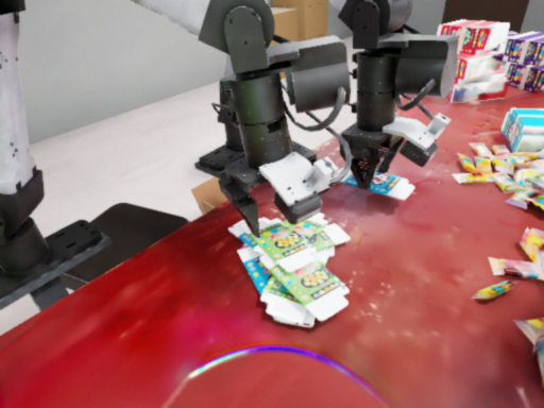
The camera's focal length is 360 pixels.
Q: Assess if the point at (169,273) is at a larger distance from the camera than the point at (249,65). (yes/no)
A: yes
Q: Depth estimate for the flat blue box located at (395,190), please. Measure in cm.
A: around 57.3cm
Q: i need the depth for the candy packet located at (506,267)
Measure in cm.
A: around 45.5cm
Q: Measure the straight-line distance from the point at (234,55) to the flat green box located at (279,250). Measure in cm.
A: around 25.9cm
Q: Guess how far the flat green box located at (279,250) is from the lens. Measure in cm.
A: around 49.2cm
Q: Say how far the flat blue box located at (395,190) is from the candy packet located at (506,267). Measure in cm.
A: around 18.5cm
Q: What is the distance between the point at (7,134) and the point at (262,235), measured point to point (cm)?
A: around 33.0cm
